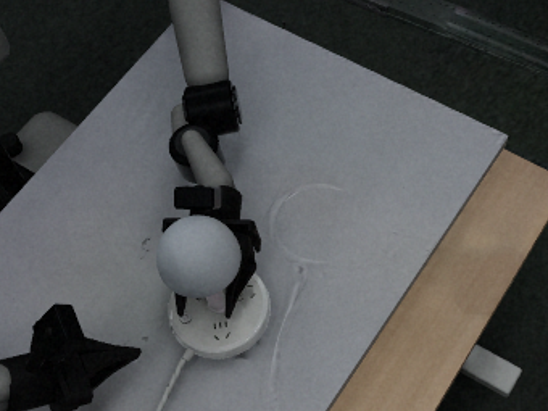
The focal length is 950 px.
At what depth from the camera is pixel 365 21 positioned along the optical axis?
2164 mm

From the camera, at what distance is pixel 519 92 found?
202.4 cm

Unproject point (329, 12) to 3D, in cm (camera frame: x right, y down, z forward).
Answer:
(12.9, -44.4, 218.9)

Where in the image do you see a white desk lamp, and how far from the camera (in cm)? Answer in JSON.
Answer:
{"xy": [205, 244], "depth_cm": 96.4}

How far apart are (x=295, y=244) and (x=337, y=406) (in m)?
0.21

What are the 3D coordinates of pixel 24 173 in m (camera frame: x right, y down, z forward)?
(-0.430, -0.056, 1.694)

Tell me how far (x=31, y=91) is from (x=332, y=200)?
1156mm

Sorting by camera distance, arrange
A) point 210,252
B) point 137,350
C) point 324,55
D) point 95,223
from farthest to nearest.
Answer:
1. point 324,55
2. point 95,223
3. point 137,350
4. point 210,252

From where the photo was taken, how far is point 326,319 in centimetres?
112.5

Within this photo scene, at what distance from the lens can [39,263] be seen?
3.947 ft

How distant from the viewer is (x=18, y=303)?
46.38 inches

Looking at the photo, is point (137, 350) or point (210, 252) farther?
point (137, 350)

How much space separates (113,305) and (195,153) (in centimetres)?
22.3

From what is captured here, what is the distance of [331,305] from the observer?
113.4cm

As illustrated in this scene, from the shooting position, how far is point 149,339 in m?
1.14

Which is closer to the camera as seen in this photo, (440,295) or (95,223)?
(440,295)

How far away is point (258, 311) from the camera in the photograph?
110.6 centimetres

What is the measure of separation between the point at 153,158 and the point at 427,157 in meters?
0.36
